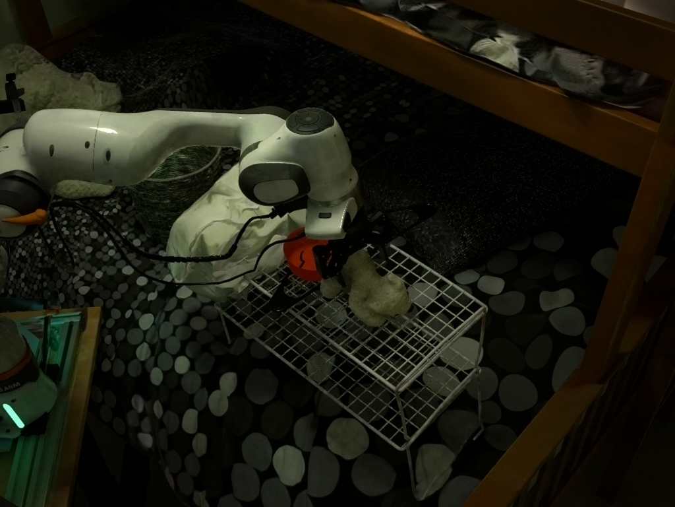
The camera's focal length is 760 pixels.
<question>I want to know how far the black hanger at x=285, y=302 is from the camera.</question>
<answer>1.41 meters.</answer>
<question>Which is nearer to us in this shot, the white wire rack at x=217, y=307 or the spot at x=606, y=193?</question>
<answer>The white wire rack at x=217, y=307.</answer>
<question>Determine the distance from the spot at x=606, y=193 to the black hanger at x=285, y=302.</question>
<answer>1.08 meters.</answer>
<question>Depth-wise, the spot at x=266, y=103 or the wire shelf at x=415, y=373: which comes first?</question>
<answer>The wire shelf at x=415, y=373.</answer>
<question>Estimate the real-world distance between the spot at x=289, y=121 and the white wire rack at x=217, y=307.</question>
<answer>0.66 meters.</answer>
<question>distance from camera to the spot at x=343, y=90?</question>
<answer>2.53 meters.</answer>
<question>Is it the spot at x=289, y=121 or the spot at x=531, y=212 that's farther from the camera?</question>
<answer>The spot at x=531, y=212.</answer>
